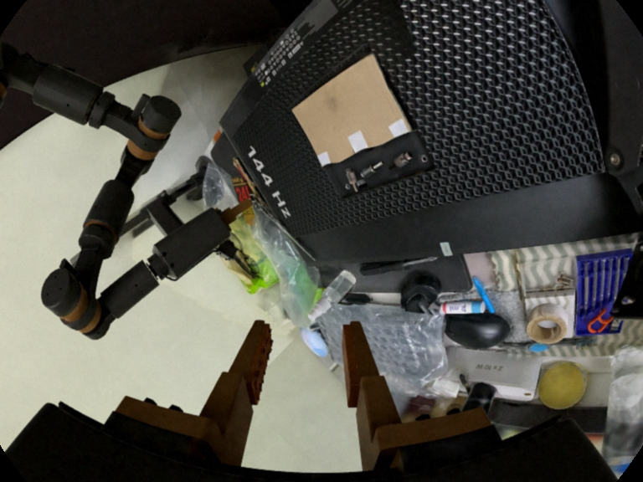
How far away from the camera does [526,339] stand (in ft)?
0.89

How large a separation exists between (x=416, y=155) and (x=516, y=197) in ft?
0.34

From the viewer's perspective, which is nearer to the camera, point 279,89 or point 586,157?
point 586,157

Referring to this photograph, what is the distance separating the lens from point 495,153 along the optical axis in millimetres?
156

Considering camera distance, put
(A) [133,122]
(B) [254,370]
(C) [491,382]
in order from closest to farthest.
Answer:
(B) [254,370]
(C) [491,382]
(A) [133,122]

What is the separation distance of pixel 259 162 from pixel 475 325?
1.223 ft

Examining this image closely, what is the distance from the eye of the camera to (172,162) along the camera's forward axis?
0.62 m

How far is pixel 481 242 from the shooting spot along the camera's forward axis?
241mm

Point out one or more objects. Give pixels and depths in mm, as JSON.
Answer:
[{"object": "large beige cardboard sheet", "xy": [355, 109], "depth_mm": 209}, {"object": "black rounded gadget", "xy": [423, 285], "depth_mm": 326}, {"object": "blue precision screwdriver case", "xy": [583, 329], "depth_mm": 196}]

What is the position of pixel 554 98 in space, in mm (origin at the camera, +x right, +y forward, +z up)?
(151, 103, 92)

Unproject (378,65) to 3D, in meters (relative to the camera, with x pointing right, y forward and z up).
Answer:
(0.045, 0.172, 0.138)

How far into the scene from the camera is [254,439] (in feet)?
1.55

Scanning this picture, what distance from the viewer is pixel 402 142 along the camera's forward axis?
0.21 m

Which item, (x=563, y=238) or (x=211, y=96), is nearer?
(x=563, y=238)

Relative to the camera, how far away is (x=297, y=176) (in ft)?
1.03

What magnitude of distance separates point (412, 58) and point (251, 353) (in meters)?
0.21

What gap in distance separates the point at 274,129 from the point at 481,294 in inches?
12.92

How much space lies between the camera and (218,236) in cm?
30.1
